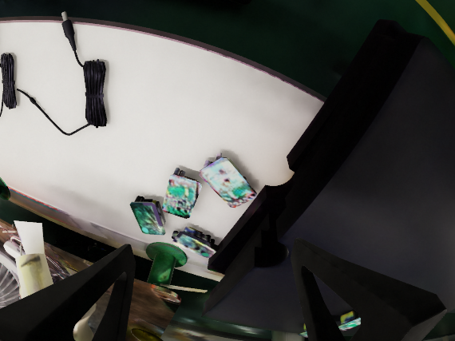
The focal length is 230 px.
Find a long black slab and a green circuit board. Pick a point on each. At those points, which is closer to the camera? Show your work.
Long black slab: at (230, 247), depth ≈ 32.7 cm
Green circuit board: at (183, 204), depth ≈ 28.8 cm
Depths: 28.8 < 32.7
Answer: green circuit board
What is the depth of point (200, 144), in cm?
24.9
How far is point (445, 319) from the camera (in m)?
0.70
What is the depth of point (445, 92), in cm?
8.0
